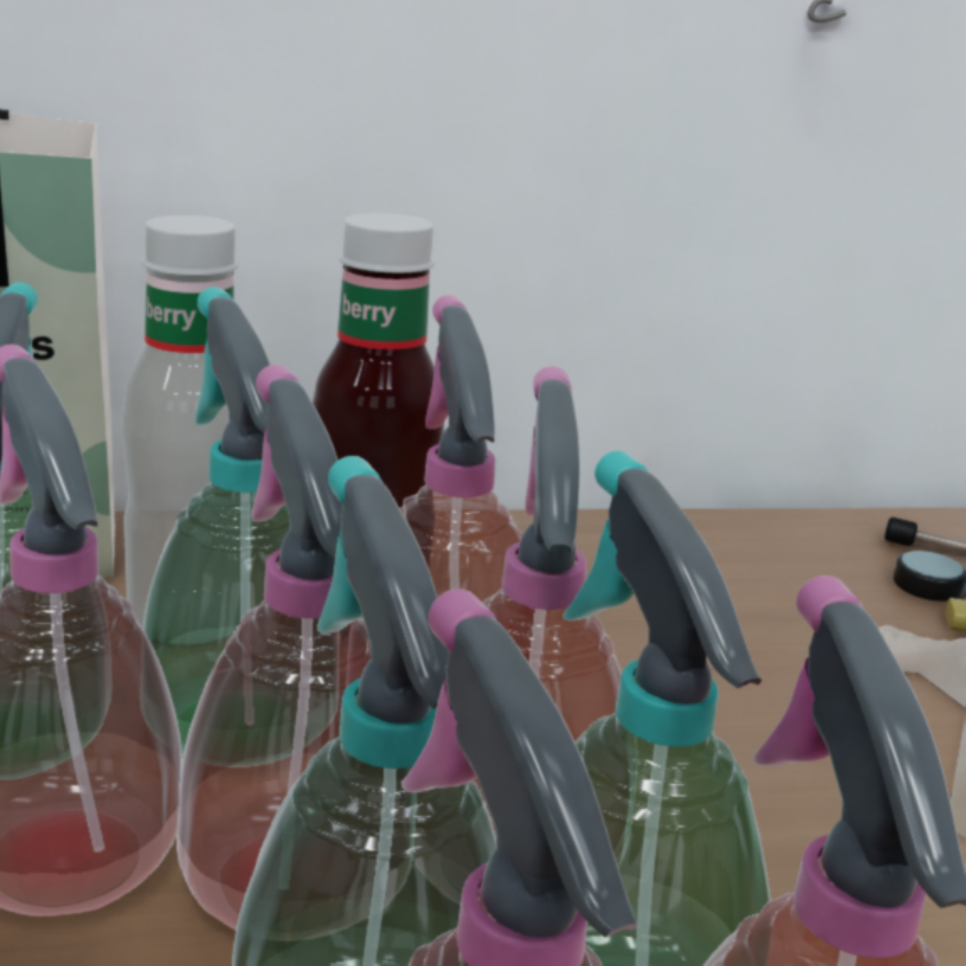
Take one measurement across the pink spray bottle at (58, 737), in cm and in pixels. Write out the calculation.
Real size ~ 11.6 cm
Edge pixels: (51, 593), (67, 914)
Size in the image = sqrt((67 - 51)**2 + (914 - 593)**2) = 321 px
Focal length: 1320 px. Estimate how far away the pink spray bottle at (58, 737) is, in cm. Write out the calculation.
Distance from the camera = focal length * real size / size in the image = 1320 * 11.6 / 321 = 47.7 cm
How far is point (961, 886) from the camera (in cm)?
28.7
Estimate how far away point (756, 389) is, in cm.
86.3
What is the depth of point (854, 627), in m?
0.329
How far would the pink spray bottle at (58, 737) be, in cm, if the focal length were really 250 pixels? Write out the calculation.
Distance from the camera = focal length * real size / size in the image = 250 * 11.6 / 321 = 9.0 cm
